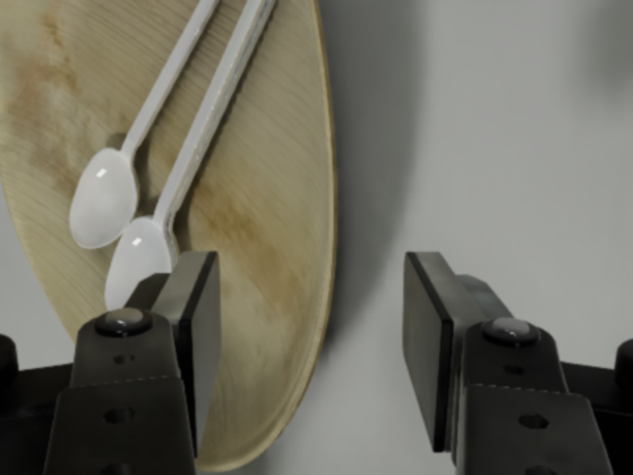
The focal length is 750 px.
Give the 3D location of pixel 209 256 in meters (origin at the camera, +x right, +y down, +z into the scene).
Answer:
(-0.019, 0.003, 0.133)

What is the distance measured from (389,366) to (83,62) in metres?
0.202

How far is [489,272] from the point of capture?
0.191 meters

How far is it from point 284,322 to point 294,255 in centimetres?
2.5

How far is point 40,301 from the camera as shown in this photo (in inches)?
17.99

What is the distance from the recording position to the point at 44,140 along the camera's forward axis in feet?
1.185

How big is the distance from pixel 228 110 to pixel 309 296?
0.244ft

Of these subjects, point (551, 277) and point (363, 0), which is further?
point (363, 0)

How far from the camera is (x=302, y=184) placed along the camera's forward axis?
23.2cm

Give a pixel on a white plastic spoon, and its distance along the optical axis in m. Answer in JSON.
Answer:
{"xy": [116, 194], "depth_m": 0.333}

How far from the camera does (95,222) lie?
33.8 cm

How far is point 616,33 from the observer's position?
15.5 centimetres

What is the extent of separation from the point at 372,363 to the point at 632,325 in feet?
0.286

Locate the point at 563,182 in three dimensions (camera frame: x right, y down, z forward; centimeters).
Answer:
(5.6, -1.2, 17.0)

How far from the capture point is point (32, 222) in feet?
1.204

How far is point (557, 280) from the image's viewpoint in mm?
176

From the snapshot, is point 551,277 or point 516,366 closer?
point 516,366

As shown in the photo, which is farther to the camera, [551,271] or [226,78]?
[226,78]
